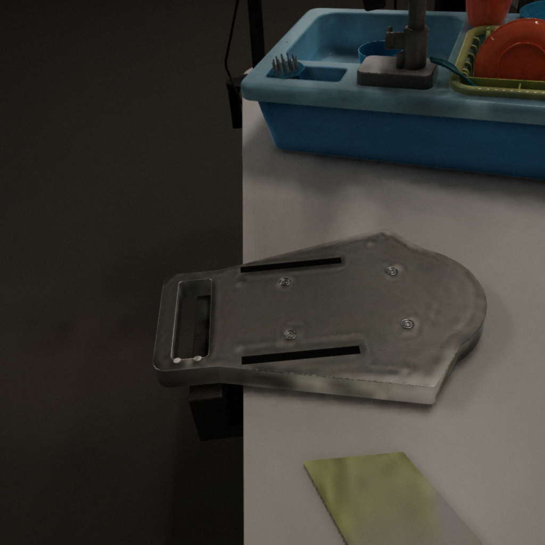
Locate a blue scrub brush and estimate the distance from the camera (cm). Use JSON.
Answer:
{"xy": [283, 73], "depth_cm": 73.0}

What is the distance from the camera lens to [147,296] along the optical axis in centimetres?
159.8

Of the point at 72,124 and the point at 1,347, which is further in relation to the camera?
the point at 72,124

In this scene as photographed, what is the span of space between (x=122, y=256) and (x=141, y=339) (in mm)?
344

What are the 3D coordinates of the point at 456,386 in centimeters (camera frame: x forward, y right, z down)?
(48.5, 14.3, 8.9)

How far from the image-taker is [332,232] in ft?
2.132

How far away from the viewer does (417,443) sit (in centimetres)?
44.9

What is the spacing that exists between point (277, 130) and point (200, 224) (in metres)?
1.080

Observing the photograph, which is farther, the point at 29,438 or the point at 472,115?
the point at 29,438

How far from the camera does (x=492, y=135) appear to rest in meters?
0.663

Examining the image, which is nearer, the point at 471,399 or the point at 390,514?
the point at 390,514

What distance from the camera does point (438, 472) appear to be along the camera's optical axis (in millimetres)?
430

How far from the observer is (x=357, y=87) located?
2.253ft

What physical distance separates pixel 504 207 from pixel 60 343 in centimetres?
115.1

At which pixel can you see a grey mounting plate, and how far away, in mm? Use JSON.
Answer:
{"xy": [382, 337], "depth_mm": 502}

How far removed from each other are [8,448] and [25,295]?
48.9 cm

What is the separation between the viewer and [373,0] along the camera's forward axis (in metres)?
0.627

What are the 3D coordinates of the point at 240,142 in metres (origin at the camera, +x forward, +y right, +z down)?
(2.176, -0.111, -0.452)

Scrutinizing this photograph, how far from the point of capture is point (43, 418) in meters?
1.327
